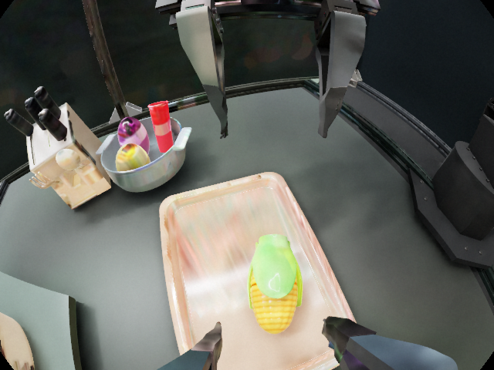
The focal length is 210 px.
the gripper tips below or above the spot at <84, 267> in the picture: below
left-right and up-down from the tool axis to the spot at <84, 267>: 21 centimetres left, then 3 centimetres down
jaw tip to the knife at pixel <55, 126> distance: 25 centimetres
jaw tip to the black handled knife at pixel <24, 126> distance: 31 centimetres
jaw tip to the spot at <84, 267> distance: 22 centimetres
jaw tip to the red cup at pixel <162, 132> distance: 26 centimetres
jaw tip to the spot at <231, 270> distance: 9 centimetres
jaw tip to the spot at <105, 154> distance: 28 centimetres
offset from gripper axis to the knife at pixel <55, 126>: 21 centimetres left, then 13 centimetres up
